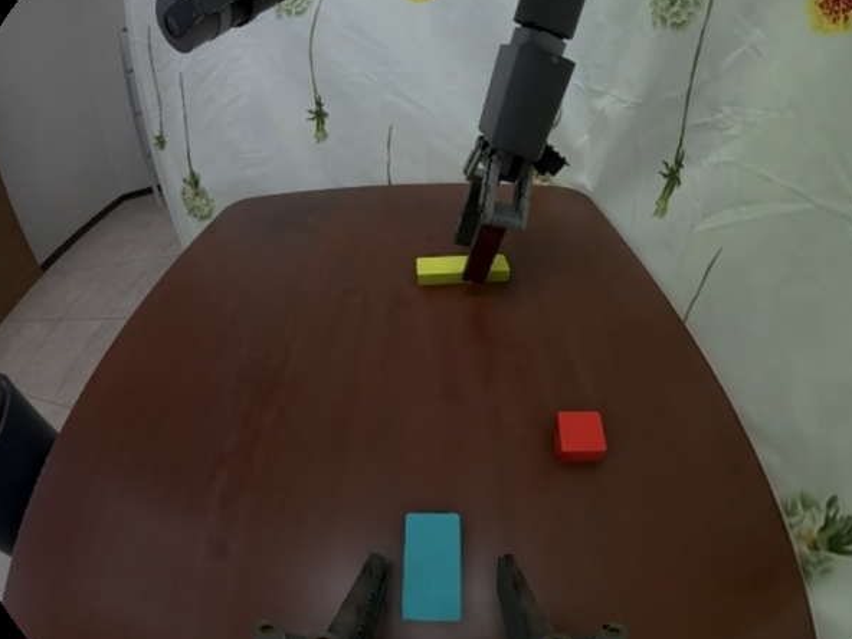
Query: To point directly at the long yellow block located at (x=436, y=272), which way does the arm need to shift in the wrist camera view, upward or downward? Reply in plain English.
Result: Go up.
Query: How far apart are the jaw tips and the red block located at (x=583, y=441)? Reply in plain English.
Result: Roughly 113 mm.
Query: How much more forward travel do the fingers need to be level with the turquoise block located at (x=431, y=544)? Reply in plain English.
Result: Estimated 10 mm.
Query: Report the horizontal and vertical correction that brings the gripper in line with point (x=94, y=502). Reply in plain English.
Result: Go 260 mm to the left and 15 mm down.
Query: In the wrist camera image, what side-to-side and up-down translation aligns the tool tip with the turquoise block located at (x=431, y=544)? Reply in plain English.
Result: Adjust 5 mm to the left and 10 mm up.
Query: For a student exercise: find the displacement, in the gripper frame, from the fingertips to point (x=595, y=274). Reply in plain English.
Result: Move the gripper 161 mm to the right, 193 mm up and 195 mm forward.
Query: How far the fingers are from point (x=295, y=567)? Reply in plain English.
Result: That's about 82 mm.
